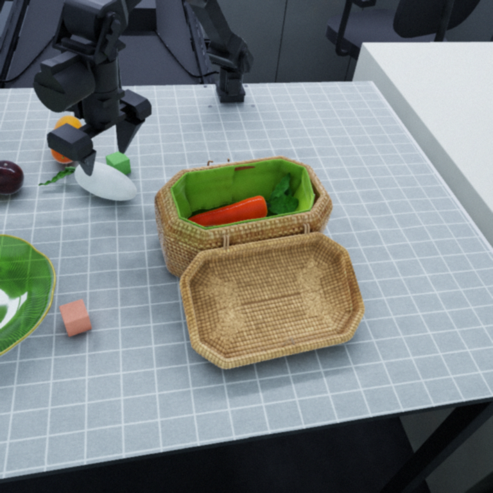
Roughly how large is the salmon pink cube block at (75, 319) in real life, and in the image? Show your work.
Physical span ≈ 4.8 cm
Edge pixels: (70, 302), (80, 333)
Span in the image = √((80 - 70)² + (333 - 302)²) = 33 px
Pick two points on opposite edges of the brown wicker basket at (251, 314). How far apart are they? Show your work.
Physical span ≈ 23.5 cm
Edge pixels: (179, 282), (326, 236)
Span in the image = √((326 - 179)² + (282 - 236)²) = 154 px
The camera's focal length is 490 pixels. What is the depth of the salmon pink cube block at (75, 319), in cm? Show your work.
Depth = focal length × physical span / span in the image = 490 × 4.8 / 33 = 71.3 cm
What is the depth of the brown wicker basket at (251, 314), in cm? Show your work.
Depth = focal length × physical span / span in the image = 490 × 23.5 / 154 = 74.8 cm
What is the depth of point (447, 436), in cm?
97.4
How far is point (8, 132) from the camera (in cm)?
102.7
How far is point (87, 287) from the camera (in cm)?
77.2
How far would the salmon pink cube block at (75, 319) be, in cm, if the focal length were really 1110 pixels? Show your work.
Depth = focal length × physical span / span in the image = 1110 × 4.8 / 33 = 161.5 cm
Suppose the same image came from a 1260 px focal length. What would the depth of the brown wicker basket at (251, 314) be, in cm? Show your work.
Depth = focal length × physical span / span in the image = 1260 × 23.5 / 154 = 192.3 cm
